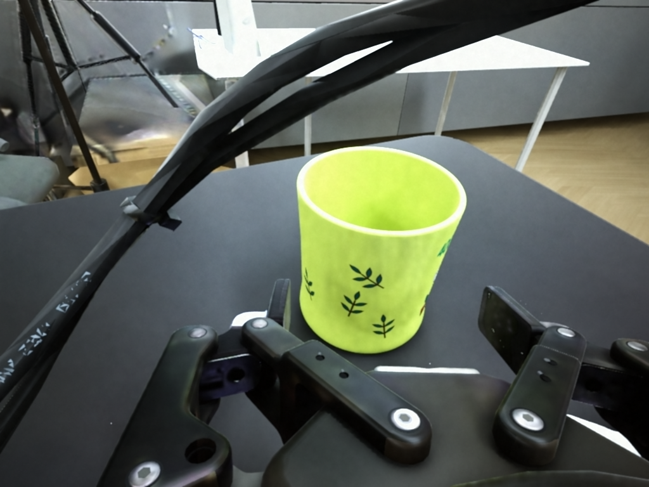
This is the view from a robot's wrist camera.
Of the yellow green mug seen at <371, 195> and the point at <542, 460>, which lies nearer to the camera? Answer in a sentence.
The point at <542, 460> sits closer.
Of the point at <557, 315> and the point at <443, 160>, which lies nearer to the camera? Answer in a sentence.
The point at <557, 315> sits closer.
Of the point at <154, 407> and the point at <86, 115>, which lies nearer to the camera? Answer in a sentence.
The point at <154, 407> sits closer.
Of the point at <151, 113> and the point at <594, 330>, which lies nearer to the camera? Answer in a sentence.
The point at <594, 330> sits closer.
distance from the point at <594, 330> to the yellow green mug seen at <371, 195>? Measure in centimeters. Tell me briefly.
About 17.4 centimeters.
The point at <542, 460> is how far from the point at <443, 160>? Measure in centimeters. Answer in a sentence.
They're about 39.2 centimeters apart.
